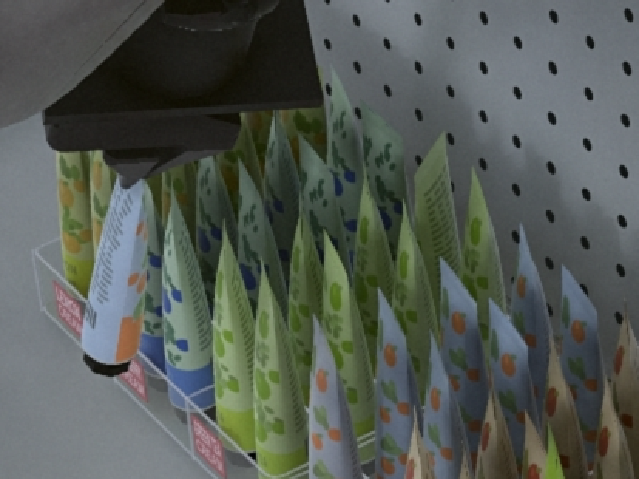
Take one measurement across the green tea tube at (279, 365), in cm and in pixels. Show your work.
Physical size ≈ 1.8 cm
Endpoints: (253, 367), (296, 365)
Apparent size = √((296 - 253)² + (367 - 365)²) = 43 px
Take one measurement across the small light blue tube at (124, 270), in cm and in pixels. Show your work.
Physical size ≈ 2.1 cm
Endpoints: (94, 266), (146, 274)
Apparent size = √((146 - 94)² + (274 - 266)²) = 53 px
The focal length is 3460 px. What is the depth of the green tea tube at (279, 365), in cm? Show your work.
Depth = focal length × physical size / apparent size = 3460 × 1.8 / 43 = 144.8 cm
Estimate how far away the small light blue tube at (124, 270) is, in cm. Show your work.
Depth = focal length × physical size / apparent size = 3460 × 2.1 / 53 = 137.1 cm
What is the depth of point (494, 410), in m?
1.365
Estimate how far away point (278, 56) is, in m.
1.250
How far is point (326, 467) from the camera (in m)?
1.405
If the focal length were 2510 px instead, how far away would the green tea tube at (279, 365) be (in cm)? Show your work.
Depth = focal length × physical size / apparent size = 2510 × 1.8 / 43 = 105.1 cm
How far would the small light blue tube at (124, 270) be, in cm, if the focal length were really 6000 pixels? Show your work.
Depth = focal length × physical size / apparent size = 6000 × 2.1 / 53 = 237.7 cm
